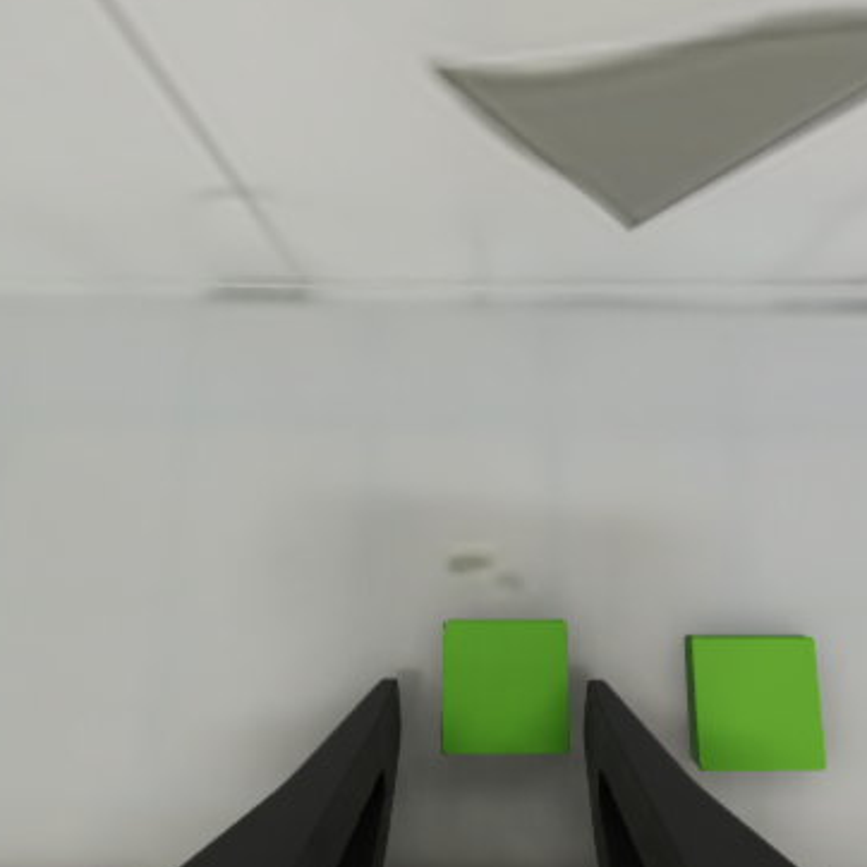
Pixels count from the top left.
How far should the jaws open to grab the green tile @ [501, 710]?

2.4 centimeters

